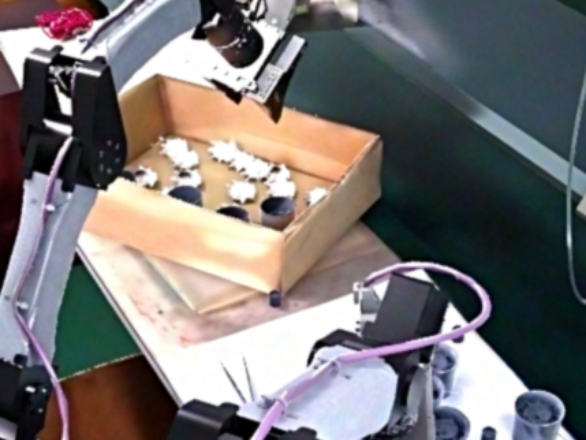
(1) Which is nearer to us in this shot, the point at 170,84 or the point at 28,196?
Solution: The point at 28,196.
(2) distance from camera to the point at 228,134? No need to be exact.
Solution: 1.7 m.
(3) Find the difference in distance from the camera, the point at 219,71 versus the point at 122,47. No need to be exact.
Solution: 0.3 m.
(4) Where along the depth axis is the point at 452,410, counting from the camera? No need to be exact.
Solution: 1.2 m.
